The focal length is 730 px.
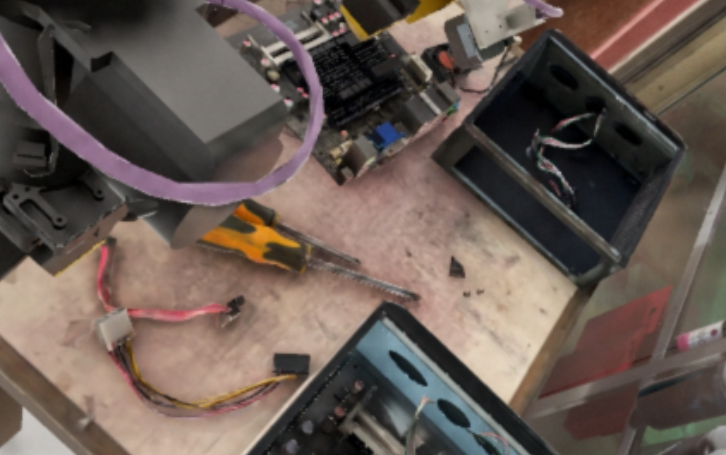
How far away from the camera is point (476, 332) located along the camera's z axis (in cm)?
60.8

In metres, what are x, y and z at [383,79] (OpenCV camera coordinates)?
(0.020, -0.140, 0.687)

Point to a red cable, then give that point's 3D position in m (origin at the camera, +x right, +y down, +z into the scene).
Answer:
(227, 313), at (-0.095, 0.060, 0.511)

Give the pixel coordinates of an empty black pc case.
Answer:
(568, 179)

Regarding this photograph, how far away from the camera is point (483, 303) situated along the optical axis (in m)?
0.624

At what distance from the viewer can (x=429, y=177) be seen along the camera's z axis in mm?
667

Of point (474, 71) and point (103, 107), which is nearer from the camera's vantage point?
point (103, 107)

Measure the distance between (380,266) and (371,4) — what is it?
0.698 ft

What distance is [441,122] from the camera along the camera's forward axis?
2.314 ft

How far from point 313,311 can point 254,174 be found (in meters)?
0.294

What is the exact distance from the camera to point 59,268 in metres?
0.381

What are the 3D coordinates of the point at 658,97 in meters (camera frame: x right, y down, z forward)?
(0.512, -0.226, 1.249)

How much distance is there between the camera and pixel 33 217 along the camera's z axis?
0.326m

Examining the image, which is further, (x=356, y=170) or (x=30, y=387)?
(x=356, y=170)

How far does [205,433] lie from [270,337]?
8.3 centimetres

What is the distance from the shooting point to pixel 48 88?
260mm

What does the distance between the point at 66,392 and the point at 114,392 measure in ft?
0.095

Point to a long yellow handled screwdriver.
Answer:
(223, 239)

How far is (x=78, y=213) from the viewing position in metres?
0.335

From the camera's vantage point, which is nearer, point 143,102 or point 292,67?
point 143,102
